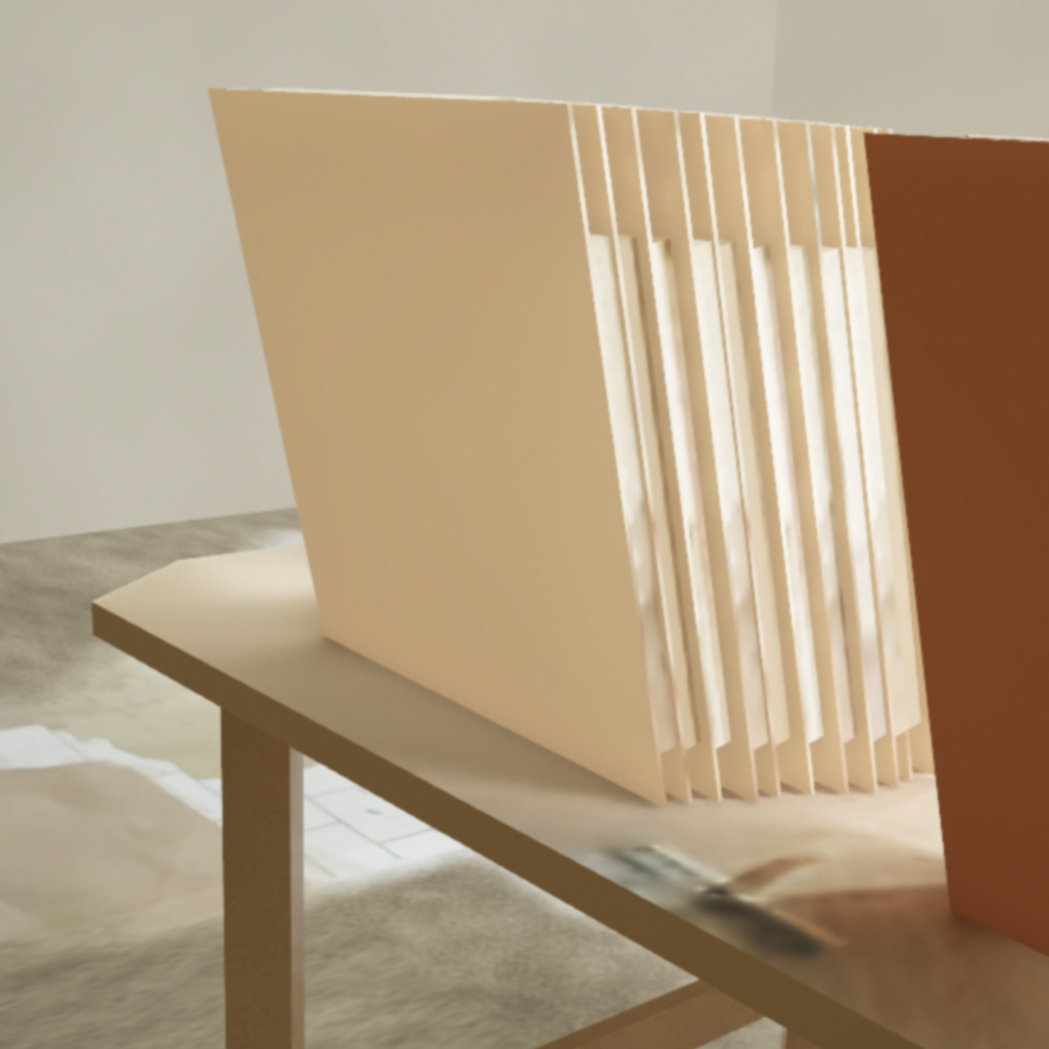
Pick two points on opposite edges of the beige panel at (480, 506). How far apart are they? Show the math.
Actual size ~ 44.9 cm
Edge pixels: (393, 93), (530, 740)
Size in pixels = sqrt((530 - 393)**2 + (740 - 93)**2) = 661 px
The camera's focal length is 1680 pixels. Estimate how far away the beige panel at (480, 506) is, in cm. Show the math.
Distance = focal length * actual size / size in pixels = 1680 * 44.9 / 661 = 114.1 cm
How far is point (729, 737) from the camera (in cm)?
109.4
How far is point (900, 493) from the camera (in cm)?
109.1
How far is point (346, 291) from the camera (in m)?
1.179
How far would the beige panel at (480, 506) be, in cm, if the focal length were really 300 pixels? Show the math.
Distance = focal length * actual size / size in pixels = 300 * 44.9 / 661 = 20.4 cm
